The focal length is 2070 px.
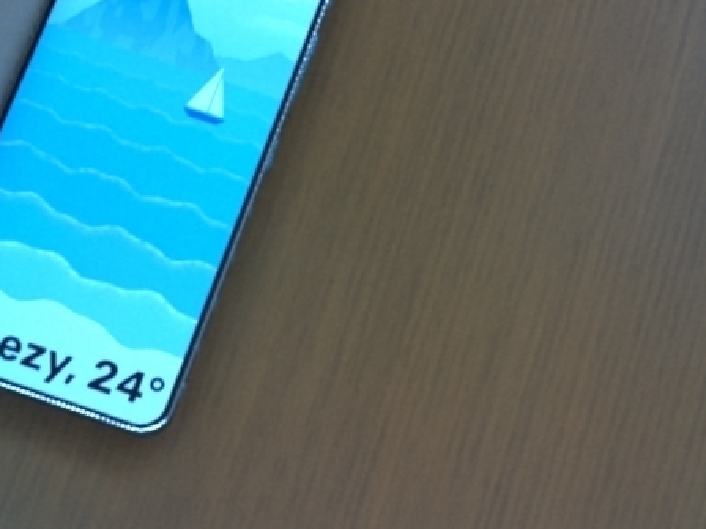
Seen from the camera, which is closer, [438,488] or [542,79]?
[438,488]

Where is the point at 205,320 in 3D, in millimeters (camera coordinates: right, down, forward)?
(-38, 14, 531)

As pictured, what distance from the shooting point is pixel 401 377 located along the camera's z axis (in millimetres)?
542

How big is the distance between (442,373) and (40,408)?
105mm

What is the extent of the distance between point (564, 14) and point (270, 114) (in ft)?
0.297

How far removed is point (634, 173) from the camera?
563 millimetres

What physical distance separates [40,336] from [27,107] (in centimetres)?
6.3

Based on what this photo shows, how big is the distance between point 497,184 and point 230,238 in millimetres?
75

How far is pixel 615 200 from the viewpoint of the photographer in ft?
1.838

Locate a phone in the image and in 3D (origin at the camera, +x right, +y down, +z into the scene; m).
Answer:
[134, 134], at (-0.058, -0.034, 0.546)

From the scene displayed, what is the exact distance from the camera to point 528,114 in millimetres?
566

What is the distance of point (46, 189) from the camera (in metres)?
0.540

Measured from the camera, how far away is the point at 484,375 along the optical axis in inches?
21.39

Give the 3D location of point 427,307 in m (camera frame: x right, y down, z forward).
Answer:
(0.020, 0.011, 0.548)

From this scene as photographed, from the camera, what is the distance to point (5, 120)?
546 millimetres

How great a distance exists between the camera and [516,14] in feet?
1.884
